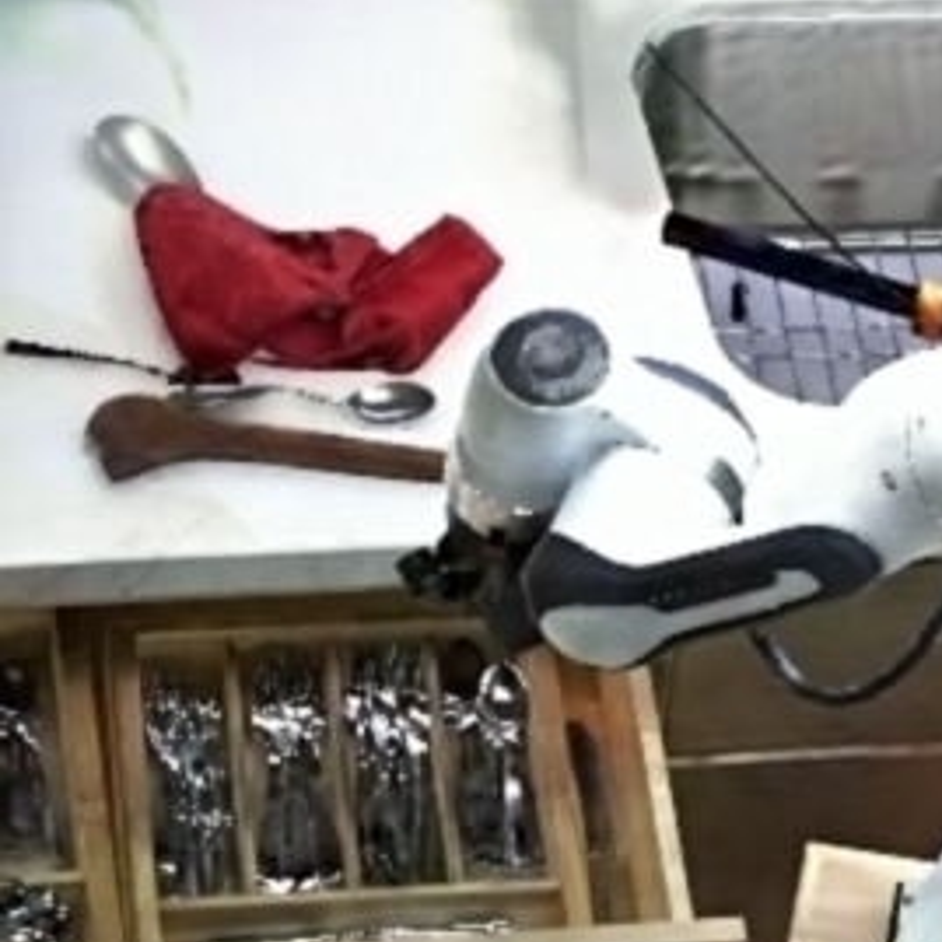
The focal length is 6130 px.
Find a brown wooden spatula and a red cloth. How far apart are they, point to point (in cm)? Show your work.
Brown wooden spatula: at (152, 432), depth: about 405.4 cm
Red cloth: at (386, 302), depth: about 410.6 cm
Difference across the image: about 17.2 cm
Depth difference = 410.6 - 405.4 = 5.2 cm
Total distance = sqrt(difference across the image^2 + depth difference^2) = sqrt(17.2^2 + 5.2^2) = 18.0 cm
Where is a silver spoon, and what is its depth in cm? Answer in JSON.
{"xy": [362, 400], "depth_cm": 410.0}
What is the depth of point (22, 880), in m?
3.970
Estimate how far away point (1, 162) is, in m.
4.210
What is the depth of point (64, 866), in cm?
404.6
